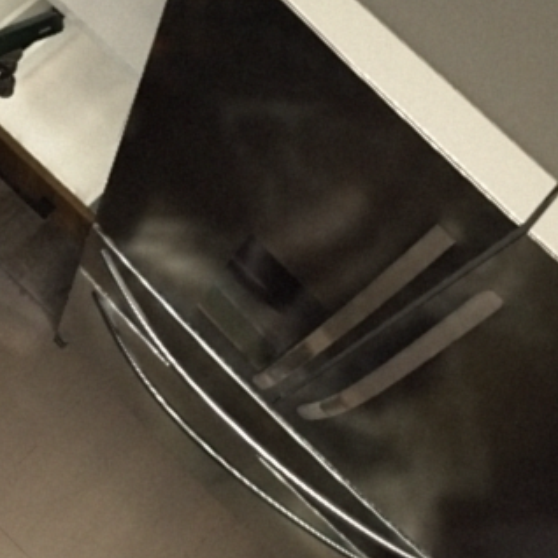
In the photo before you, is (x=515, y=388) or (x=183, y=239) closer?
(x=515, y=388)

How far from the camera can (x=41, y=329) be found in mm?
2679

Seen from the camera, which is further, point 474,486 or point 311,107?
point 474,486

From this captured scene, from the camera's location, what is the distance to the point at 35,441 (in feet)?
8.52

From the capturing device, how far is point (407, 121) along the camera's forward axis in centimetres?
102.1

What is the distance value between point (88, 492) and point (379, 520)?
0.96 meters

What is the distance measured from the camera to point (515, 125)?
1077 mm

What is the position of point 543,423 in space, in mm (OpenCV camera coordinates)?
(304, 165, 1261)

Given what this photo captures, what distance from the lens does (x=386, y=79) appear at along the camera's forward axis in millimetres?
1024

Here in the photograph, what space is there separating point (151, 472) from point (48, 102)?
1019mm

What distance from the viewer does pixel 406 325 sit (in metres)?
1.31

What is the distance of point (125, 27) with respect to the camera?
6.693 ft

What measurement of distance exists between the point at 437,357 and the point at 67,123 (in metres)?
1.09

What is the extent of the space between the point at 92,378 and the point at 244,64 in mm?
1665

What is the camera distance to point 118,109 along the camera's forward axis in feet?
7.04

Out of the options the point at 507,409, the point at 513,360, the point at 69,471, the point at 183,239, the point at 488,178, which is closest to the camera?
the point at 488,178

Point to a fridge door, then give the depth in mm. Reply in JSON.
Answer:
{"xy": [253, 121], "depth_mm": 1225}

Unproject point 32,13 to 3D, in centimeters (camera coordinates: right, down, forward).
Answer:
(-51.3, -55.2, 210.6)
